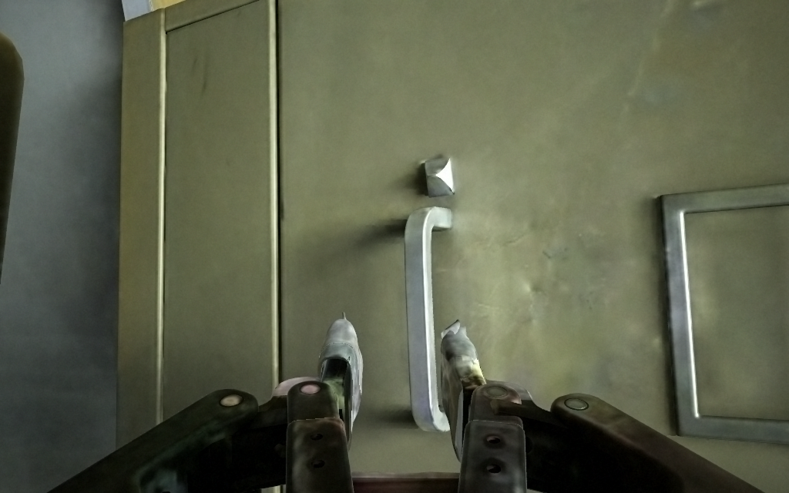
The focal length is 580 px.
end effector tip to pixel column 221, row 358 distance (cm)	15.4
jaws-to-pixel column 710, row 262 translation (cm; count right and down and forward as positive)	(11.3, -2.5, 1.6)
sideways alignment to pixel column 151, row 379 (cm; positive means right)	-14.5
